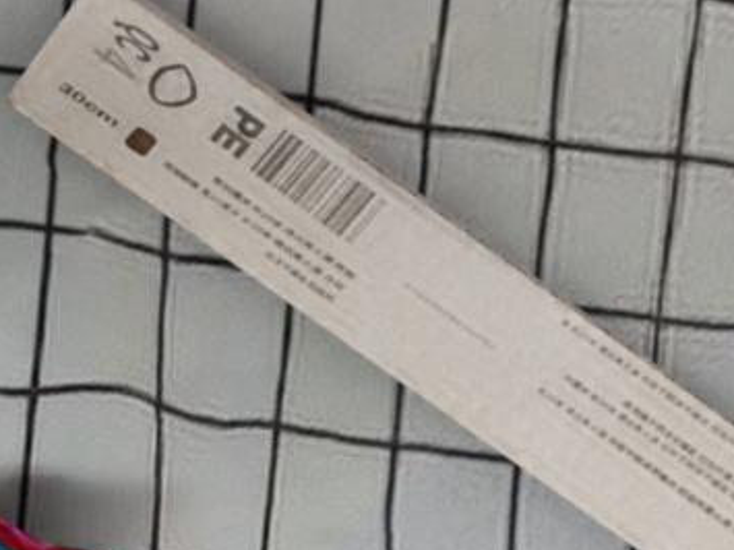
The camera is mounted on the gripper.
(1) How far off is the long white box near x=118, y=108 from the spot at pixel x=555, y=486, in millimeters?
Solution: Best guess: 152 mm.
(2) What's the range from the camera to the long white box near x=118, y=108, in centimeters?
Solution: It's about 25.3 cm away.
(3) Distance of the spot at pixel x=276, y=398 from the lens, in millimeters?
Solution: The depth is 308 mm.
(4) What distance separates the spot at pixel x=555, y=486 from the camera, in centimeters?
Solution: About 27.2 cm from the camera.
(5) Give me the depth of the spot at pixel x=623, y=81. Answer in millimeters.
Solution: Roughly 298 mm from the viewpoint.
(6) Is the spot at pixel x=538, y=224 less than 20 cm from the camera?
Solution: no
